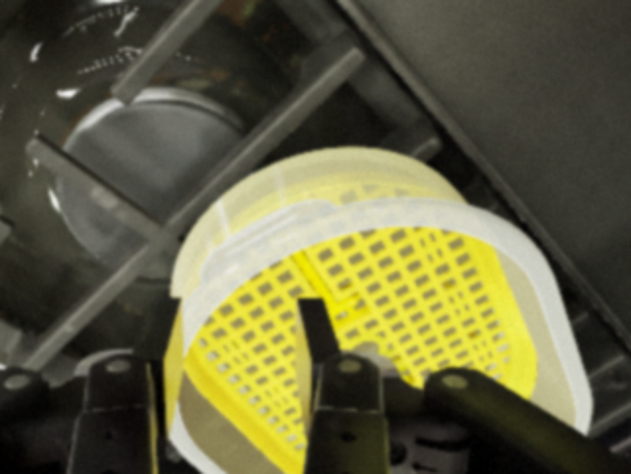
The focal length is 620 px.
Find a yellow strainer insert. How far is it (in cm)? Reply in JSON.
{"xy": [233, 407], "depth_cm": 33.3}
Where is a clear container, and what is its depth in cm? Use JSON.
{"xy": [275, 218], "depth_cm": 21.5}
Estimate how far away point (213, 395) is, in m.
0.318
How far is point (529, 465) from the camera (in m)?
0.096
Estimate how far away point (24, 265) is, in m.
0.362
